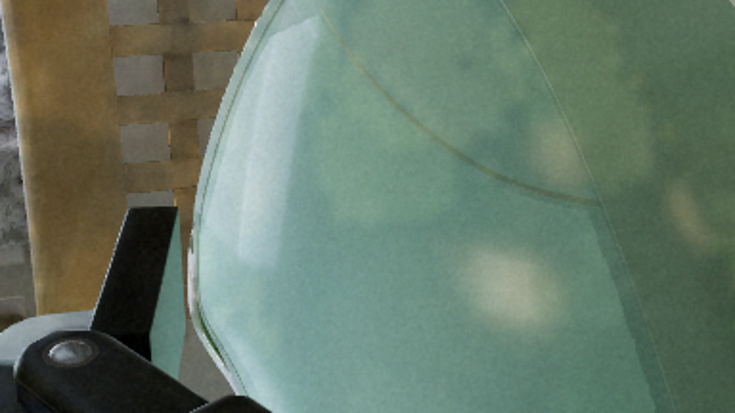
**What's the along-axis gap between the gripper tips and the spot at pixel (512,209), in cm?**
5.7

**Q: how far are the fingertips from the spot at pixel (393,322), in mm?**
97

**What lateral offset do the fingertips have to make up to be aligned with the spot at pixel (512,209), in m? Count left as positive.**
-0.020

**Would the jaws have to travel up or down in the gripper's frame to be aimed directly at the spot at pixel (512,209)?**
down

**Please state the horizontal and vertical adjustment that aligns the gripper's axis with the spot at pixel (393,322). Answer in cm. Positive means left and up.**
(0.2, -6.1)

